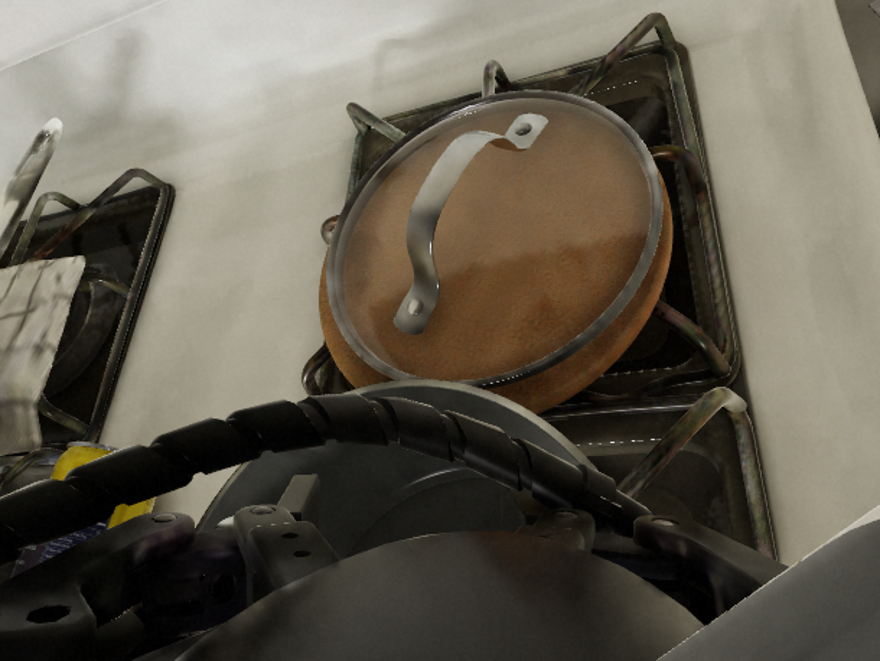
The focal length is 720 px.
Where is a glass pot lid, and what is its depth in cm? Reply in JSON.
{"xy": [496, 286], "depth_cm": 31.2}
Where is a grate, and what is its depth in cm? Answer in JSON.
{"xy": [752, 479], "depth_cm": 28.6}
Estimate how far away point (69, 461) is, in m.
0.388
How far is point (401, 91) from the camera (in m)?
0.512
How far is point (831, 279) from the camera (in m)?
0.311
